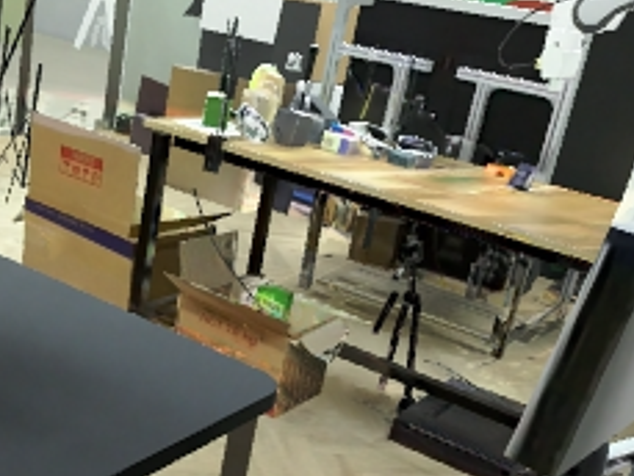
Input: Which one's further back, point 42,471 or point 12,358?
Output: Point 12,358
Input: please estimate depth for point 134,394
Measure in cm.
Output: 108.9 centimeters
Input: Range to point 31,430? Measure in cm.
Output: 95.5 centimeters
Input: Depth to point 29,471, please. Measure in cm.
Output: 87.6 centimeters
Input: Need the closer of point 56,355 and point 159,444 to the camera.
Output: Point 159,444
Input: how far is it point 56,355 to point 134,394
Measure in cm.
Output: 13.9 centimeters
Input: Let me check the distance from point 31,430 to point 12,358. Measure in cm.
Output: 18.8 centimeters
